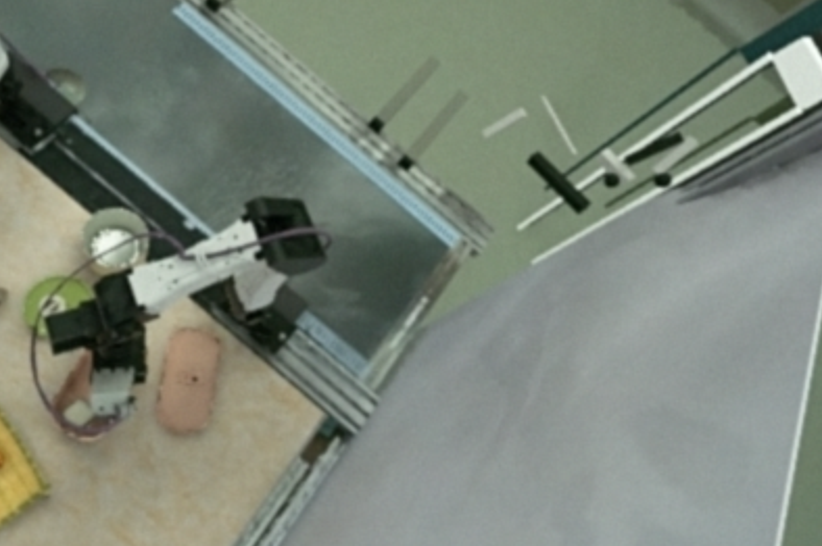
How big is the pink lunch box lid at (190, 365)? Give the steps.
Actual size ≈ 19.2 cm
Edges: (179, 433), (197, 327)
Apparent size = √((197 − 179)² + (433 − 327)²) = 108 px
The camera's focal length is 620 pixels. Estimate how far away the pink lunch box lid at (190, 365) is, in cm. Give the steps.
Depth = focal length × actual size / apparent size = 620 × 19.2 / 108 = 110.2 cm
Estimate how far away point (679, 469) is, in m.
0.433
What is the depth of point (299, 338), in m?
1.231
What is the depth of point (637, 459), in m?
0.475
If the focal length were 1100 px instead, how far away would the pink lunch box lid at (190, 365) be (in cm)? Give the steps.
Depth = focal length × actual size / apparent size = 1100 × 19.2 / 108 = 195.6 cm
